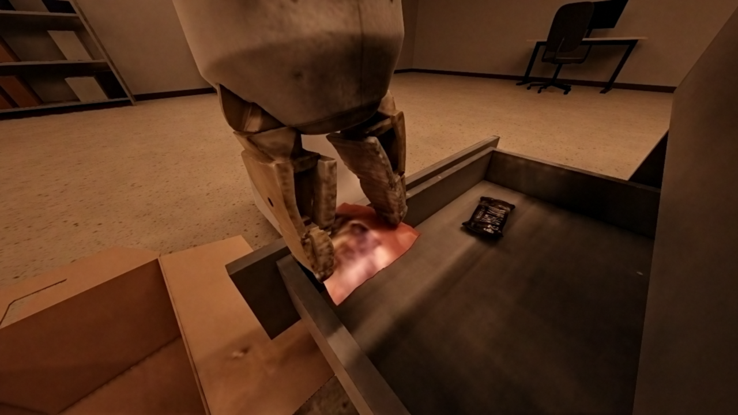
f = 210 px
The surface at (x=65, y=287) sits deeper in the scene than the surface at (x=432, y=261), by 9.7cm.
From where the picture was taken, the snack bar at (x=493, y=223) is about 38.5cm away.
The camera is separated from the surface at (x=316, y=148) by 62.0cm.
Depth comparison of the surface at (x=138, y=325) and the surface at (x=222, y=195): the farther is the surface at (x=222, y=195).
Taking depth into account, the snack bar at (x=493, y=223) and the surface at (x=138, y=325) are 83.6cm apart.
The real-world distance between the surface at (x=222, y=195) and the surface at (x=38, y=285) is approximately 78.9cm.
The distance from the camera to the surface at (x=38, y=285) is 45.1cm.
